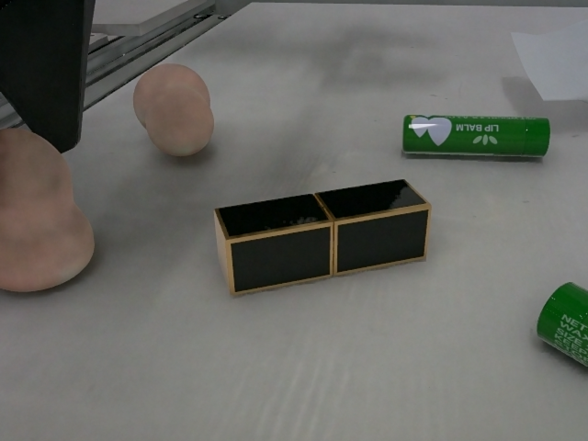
- Let me know the depth of the beige makeup sponge at x=174, y=116.
(1) 19.7 cm
(2) 13.6 cm
(3) 28.6 cm
- (3) 28.6 cm
- Looking at this photo, what's the depth of the green tube at x=550, y=323?
(1) 10.5 cm
(2) 6.5 cm
(3) 17.0 cm
- (3) 17.0 cm
- From where this photo was taken, how far away is point x=70, y=118?
(1) 22.9 cm
(2) 11.8 cm
(3) 6.1 cm
(4) 3.1 cm
- (1) 22.9 cm
- Taking 40 cm as the threshold, is point x=442, y=297 beyond it from the camera?
(1) No
(2) Yes
- (1) No
- Is the distance from the camera to point x=318, y=223 greater than the distance to point x=528, y=178?
(1) No
(2) Yes
- (1) No
- Depth reading at point x=572, y=401?
(1) 34.0 cm
(2) 16.1 cm
- (2) 16.1 cm
